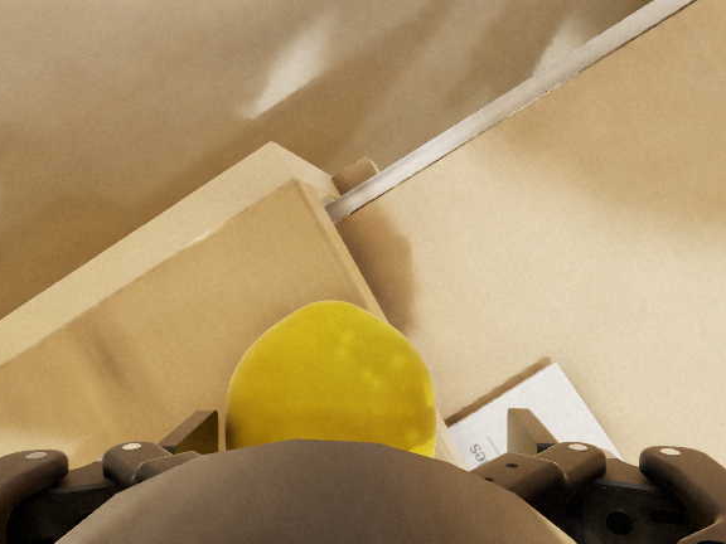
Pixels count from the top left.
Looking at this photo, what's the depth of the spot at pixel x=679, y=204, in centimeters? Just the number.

22.0

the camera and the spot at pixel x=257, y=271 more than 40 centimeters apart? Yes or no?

no

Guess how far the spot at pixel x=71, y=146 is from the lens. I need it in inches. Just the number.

13.4

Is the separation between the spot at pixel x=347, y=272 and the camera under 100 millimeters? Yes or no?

no

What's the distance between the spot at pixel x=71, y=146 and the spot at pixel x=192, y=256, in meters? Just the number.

0.164

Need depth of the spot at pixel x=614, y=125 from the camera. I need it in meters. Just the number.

0.226

